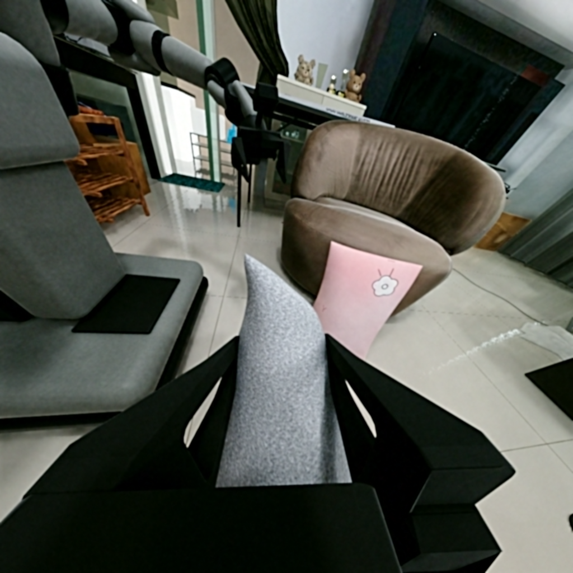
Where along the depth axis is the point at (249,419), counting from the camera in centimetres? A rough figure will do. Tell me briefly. It's roughly 9 centimetres from the lens.
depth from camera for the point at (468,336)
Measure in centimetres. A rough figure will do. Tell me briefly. 93 centimetres, roughly.
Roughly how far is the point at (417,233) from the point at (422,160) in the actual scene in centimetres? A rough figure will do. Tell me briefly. About 47 centimetres, straight-line.
